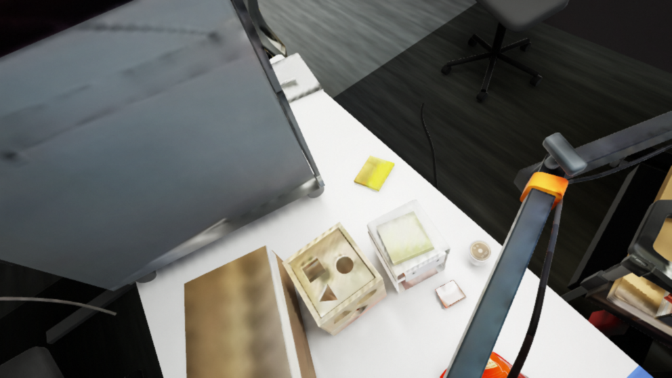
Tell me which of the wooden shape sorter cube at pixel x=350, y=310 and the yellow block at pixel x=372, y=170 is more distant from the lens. The yellow block.
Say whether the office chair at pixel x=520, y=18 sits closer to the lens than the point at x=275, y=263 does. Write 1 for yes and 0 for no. 0
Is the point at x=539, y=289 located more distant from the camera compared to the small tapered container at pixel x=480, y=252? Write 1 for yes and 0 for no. 0
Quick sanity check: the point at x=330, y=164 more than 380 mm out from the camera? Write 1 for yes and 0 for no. 1
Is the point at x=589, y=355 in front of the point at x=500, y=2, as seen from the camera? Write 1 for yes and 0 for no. 1
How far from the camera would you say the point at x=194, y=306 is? 609 mm.
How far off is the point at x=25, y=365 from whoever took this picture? 993 mm.
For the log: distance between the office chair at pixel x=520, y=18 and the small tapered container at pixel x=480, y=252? 1210 mm.
